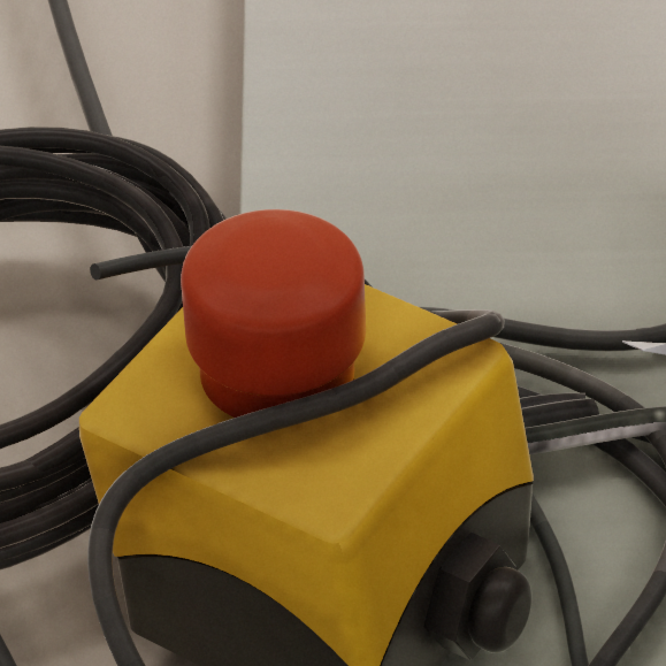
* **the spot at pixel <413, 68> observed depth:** 0.810 meters
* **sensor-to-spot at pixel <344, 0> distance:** 0.835 meters
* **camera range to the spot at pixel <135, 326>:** 0.752 meters
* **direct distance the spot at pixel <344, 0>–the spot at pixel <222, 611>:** 0.259 meters
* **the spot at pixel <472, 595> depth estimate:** 0.622 meters
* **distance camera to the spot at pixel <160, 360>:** 0.632 meters
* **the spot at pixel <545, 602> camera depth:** 0.658 meters
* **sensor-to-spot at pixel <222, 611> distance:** 0.626 meters
